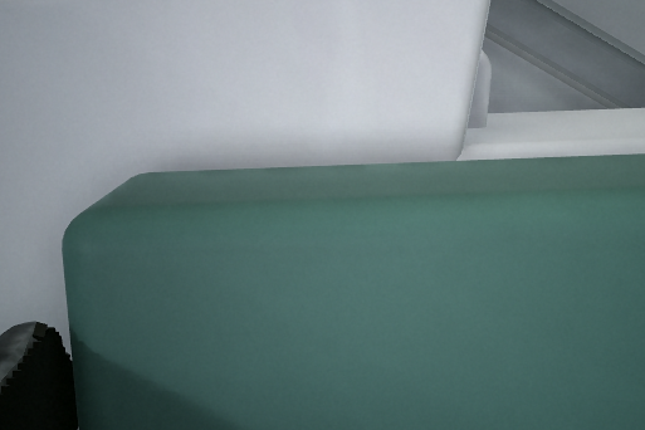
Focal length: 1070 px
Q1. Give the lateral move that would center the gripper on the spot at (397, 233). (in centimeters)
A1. left: 1.2 centimeters

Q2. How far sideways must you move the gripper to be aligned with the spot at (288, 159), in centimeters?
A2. left: 2.7 centimeters

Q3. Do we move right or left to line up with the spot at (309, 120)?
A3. left

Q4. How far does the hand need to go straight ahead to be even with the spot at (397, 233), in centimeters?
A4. approx. 0.5 centimeters

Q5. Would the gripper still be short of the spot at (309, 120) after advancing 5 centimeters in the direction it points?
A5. no

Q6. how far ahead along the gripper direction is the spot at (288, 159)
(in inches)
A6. approx. 1.2 inches

